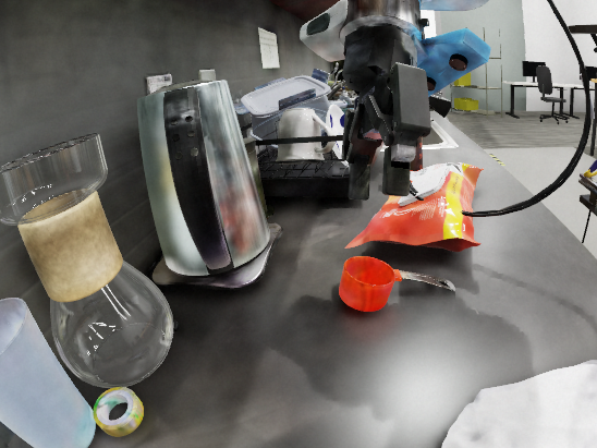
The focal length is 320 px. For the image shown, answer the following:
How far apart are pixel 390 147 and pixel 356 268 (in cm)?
14.4

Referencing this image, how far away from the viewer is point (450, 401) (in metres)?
0.200

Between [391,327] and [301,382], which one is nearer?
[301,382]

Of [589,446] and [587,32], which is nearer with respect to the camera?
[589,446]

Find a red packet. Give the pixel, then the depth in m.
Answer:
(450,195), 0.379 m

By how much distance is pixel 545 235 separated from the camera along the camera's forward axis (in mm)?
350

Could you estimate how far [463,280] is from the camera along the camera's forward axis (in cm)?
32.0

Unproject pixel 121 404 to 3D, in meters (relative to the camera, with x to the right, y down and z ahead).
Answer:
(-0.166, 0.167, 0.236)

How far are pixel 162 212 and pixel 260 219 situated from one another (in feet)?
0.409

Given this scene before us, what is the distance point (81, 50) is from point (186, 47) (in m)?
0.256

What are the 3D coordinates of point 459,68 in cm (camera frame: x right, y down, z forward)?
(16.0, -15.7, 27.0)

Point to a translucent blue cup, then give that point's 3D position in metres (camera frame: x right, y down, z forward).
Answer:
(45,386), at (-0.186, 0.120, 0.164)

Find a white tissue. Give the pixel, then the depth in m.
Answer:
[562, 420], 0.142 m

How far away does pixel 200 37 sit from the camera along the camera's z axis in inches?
21.68

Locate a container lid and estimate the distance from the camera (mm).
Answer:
(256, 101), 661 mm

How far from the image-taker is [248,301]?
0.358 metres

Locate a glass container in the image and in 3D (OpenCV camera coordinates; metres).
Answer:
(106, 314), at (-0.160, 0.077, 0.229)

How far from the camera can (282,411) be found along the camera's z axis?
0.225 metres

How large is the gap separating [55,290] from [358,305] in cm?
27.2

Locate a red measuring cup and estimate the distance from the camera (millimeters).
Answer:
(363, 276), 340 millimeters

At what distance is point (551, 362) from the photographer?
194mm

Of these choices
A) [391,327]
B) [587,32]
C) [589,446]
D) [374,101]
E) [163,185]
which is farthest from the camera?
[587,32]

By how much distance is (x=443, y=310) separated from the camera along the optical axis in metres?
0.289
